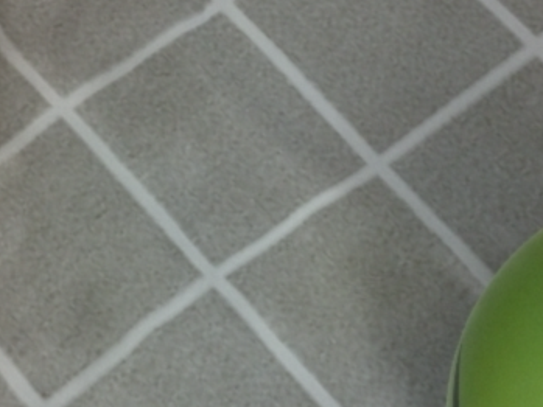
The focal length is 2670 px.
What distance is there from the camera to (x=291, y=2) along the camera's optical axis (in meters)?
0.510

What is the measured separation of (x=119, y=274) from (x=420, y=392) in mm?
60

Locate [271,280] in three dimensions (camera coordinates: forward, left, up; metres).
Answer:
(0.478, 0.000, -0.014)

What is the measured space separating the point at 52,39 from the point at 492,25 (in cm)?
8.4

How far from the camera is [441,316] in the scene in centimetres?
47.5

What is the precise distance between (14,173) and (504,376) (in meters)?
0.129

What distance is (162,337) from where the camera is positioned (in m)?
0.475

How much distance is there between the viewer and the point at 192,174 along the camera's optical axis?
0.491 meters

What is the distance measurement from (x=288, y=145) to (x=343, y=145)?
0.033ft

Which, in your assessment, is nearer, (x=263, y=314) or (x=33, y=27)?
(x=263, y=314)

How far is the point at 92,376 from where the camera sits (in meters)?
0.475

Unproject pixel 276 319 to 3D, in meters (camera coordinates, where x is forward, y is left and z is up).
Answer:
(0.474, -0.001, -0.021)

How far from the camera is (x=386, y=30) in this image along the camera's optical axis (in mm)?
505

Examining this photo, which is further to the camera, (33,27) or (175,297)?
(33,27)

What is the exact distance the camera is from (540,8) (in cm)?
50.4

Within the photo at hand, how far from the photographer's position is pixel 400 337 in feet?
1.549

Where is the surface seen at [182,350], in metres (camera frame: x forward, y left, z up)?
(0.473, 0.016, -0.026)

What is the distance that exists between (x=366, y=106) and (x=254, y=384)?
0.202ft

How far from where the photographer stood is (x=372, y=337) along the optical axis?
1.549ft

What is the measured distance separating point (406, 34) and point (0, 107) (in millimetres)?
78
